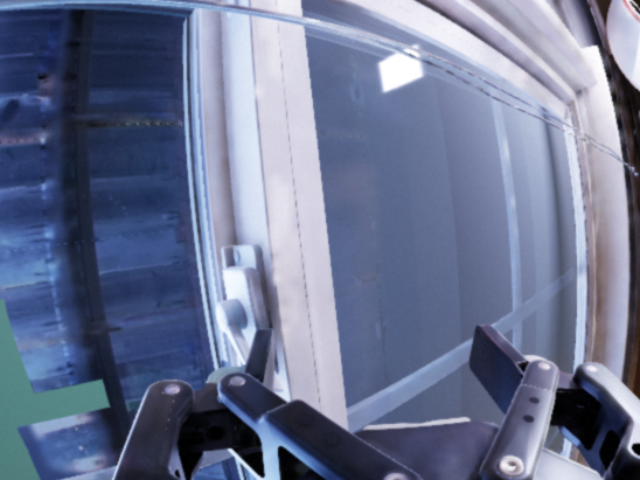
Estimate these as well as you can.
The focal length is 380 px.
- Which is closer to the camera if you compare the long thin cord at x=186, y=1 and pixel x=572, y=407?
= long thin cord at x=186, y=1
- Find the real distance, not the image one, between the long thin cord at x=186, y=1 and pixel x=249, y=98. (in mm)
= 88
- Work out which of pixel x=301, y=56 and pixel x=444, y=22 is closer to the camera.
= pixel x=301, y=56
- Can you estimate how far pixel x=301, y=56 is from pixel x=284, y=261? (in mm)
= 102
